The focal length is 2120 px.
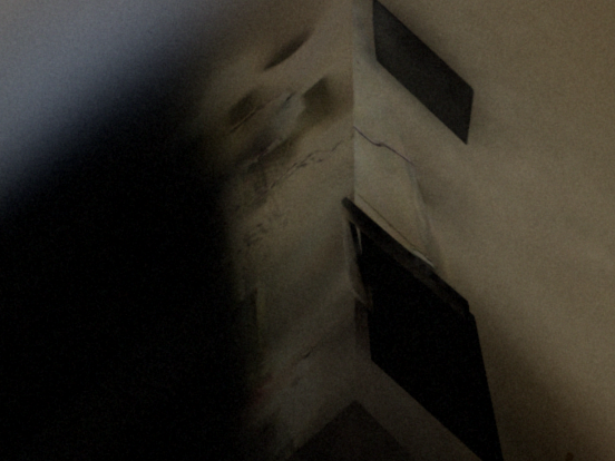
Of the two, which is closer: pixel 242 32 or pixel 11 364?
pixel 242 32

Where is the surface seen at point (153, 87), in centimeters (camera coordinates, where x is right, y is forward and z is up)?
(-19.0, 262.2, 17.7)

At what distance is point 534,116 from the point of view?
2648 millimetres

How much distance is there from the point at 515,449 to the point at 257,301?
54.6 cm

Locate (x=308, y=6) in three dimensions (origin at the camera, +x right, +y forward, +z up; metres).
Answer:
(0.001, 2.780, 0.294)

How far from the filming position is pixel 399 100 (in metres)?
2.978

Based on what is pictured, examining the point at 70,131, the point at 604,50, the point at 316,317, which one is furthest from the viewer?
the point at 316,317

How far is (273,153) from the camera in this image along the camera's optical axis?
304.6cm

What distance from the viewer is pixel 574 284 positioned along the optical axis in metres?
2.917

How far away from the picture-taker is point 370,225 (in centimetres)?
335.9

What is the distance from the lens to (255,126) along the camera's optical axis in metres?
2.933

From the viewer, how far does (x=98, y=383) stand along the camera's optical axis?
10.455 feet

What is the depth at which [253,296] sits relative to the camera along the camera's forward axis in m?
3.404

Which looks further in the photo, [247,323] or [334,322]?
[334,322]

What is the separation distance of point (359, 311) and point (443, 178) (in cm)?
81.8

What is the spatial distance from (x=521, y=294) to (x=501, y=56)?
0.594 metres

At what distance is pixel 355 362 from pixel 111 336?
1.051 metres

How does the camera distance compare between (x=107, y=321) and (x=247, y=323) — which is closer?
(x=107, y=321)

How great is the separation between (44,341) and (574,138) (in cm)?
81.1

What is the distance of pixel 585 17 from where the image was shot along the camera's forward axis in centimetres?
235.8

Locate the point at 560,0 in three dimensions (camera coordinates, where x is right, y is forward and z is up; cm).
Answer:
(28.4, 237.8, 25.8)

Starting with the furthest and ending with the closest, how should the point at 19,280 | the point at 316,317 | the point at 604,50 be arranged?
1. the point at 316,317
2. the point at 19,280
3. the point at 604,50

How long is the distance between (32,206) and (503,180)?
0.656 metres
